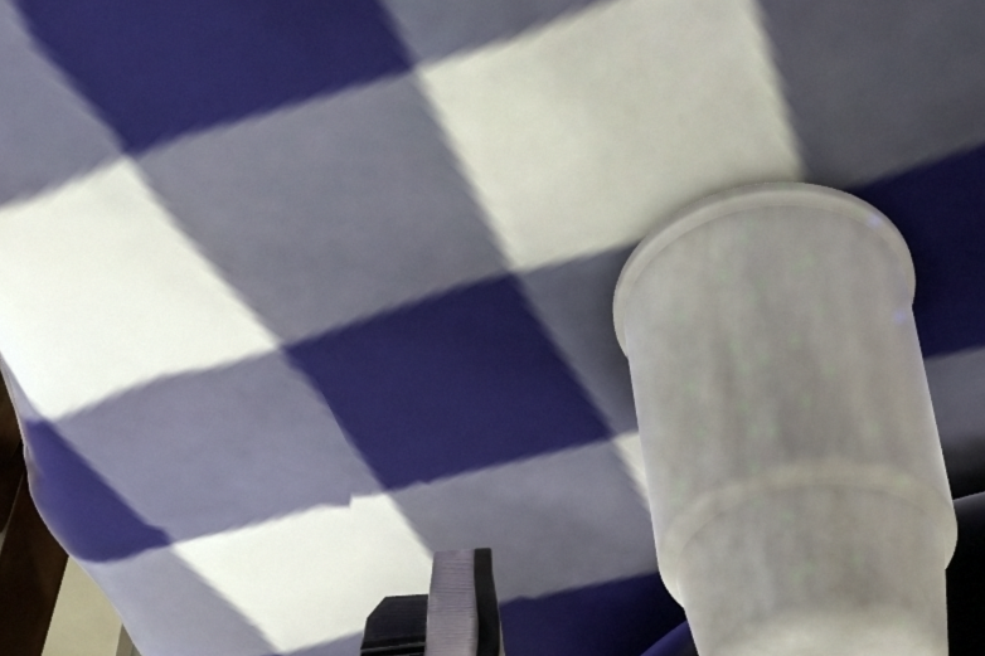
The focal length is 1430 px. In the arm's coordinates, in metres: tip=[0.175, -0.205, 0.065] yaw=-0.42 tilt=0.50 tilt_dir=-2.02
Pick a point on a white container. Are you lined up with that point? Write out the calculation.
White container: at (748, 422)
Where the gripper would land: (749, 480)
Offset right in the image ≈ 0.001 m
Offset up in the image ≈ 0.001 m
Image right, in the arm's axes = (cos(yaw), sin(yaw)) = (cos(-0.42), sin(-0.42)) = (0.913, -0.408)
Image up, in the arm's axes = (-sin(yaw), cos(yaw)) = (0.408, 0.913)
Move = offset right * image right + offset up * image up = 0.001 * (0.913, -0.408) + 0.001 * (0.408, 0.913) = (0.001, 0.001) m
New position = tip + move = (0.175, -0.205) + (0.001, 0.001) = (0.176, -0.204) m
Length of the move = sqrt(0.001^2 + 0.001^2) = 0.001 m
Lined up (within 0.02 m)? 0.001 < 0.02, so yes
